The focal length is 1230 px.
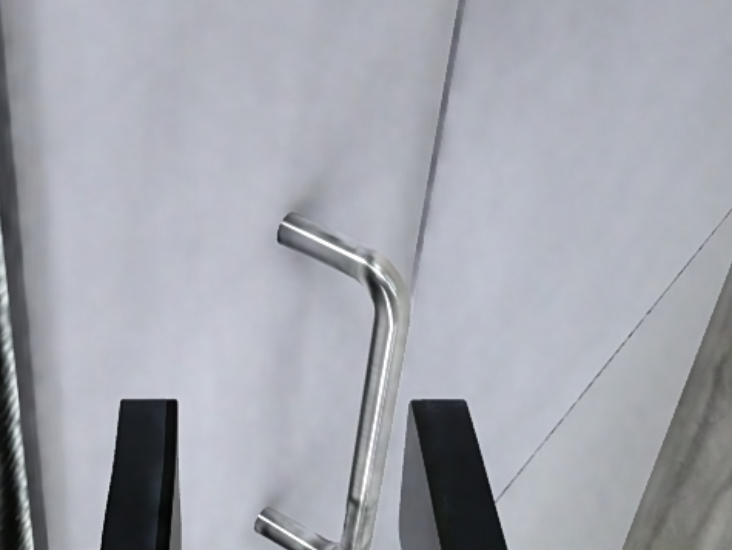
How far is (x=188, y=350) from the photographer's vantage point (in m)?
0.27

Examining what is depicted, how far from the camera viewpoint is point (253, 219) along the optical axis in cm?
27.6

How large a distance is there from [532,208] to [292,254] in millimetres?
177

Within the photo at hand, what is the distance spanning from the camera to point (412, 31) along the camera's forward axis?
0.31 meters

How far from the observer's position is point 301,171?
0.941 ft

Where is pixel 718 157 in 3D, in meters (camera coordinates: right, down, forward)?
(0.198, -0.065, 0.732)

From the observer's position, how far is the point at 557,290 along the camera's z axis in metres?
0.54

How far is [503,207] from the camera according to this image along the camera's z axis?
42.7cm

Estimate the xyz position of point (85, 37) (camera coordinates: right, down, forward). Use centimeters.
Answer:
(-4.6, -3.9, 20.1)

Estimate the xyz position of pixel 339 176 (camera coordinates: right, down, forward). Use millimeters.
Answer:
(-7, -24, 306)

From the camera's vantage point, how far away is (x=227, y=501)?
1.065 feet

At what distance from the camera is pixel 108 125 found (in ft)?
0.71

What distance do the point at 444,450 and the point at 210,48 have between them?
12.1 cm

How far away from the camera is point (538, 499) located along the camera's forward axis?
702mm
